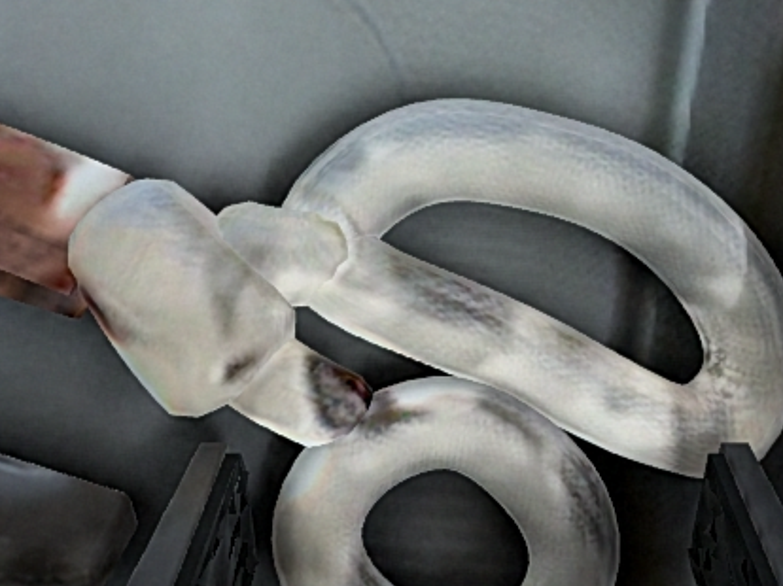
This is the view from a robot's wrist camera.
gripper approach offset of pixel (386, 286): 1.2 centimetres
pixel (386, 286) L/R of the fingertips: Left
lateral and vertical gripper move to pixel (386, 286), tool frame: Left 1.3 centimetres, then up 3.1 centimetres
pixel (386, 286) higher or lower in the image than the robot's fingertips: Higher
